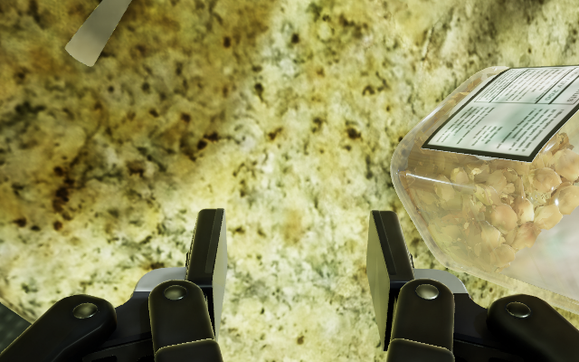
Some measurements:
> ok so point [408, 220] and point [86, 50], which one is further away from the camera in this shot
Point [408, 220] is further.
> ok so point [471, 309] and point [133, 23], which one is further away from the camera in this shot
Point [133, 23] is further.
> ok so point [3, 86] and point [293, 247], which one is further away from the camera in this shot
Point [293, 247] is further.
> What's the camera's distance to point [242, 188] (millimetres)?
I'd say 363 mm.
> If you stretched a string from point [408, 220] straight to point [293, 247], how long would it be (millimetres)?
I get 91 mm.
> dist point [86, 50] to point [3, 86] (millimetres)?
~44 mm
> need distance point [242, 188] to point [471, 309]
In millimetres, please.
Looks like 238 mm.
